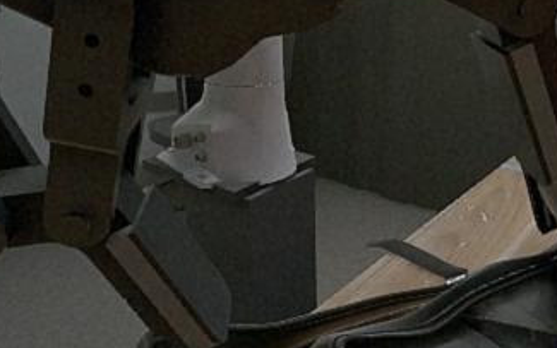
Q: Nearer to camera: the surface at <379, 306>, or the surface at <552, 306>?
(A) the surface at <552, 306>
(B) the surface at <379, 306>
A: (A) the surface at <552, 306>
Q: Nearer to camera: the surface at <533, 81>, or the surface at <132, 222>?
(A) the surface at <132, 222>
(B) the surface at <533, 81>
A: (B) the surface at <533, 81>
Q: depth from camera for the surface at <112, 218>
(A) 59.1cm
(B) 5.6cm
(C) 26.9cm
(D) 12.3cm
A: (D) 12.3cm
